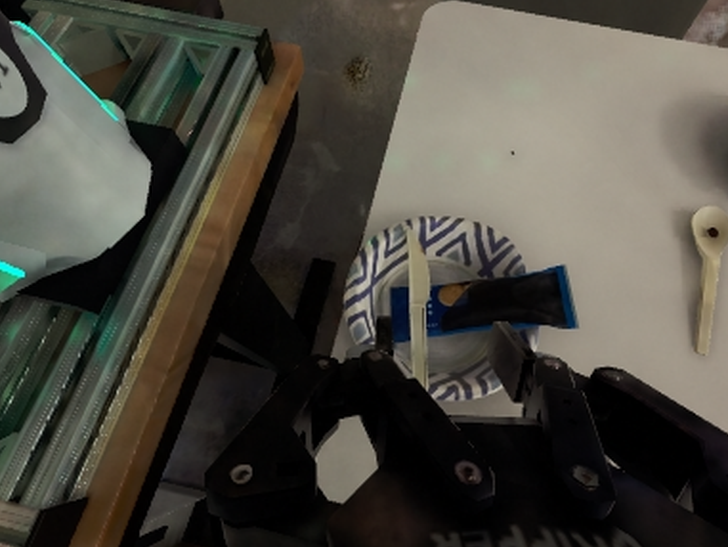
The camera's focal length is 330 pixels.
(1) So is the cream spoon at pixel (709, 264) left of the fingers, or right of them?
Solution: Right.
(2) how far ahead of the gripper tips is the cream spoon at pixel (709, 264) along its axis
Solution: 13.4 centimetres.
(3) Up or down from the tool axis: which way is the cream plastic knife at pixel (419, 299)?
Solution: Down.
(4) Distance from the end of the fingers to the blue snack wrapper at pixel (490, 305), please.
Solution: 9.7 centimetres.
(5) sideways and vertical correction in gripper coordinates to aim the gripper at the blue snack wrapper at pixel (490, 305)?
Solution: Right: 5.4 centimetres, down: 1.5 centimetres.
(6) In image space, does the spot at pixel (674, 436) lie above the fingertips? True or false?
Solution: False.
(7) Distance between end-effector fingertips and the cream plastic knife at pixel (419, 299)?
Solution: 8.1 centimetres.
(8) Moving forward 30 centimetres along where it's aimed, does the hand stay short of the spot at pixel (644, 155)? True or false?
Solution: False.
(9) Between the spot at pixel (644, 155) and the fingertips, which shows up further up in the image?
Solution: The spot at pixel (644, 155).
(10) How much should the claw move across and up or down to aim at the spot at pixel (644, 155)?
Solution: Right: 24.9 centimetres, up: 9.2 centimetres.
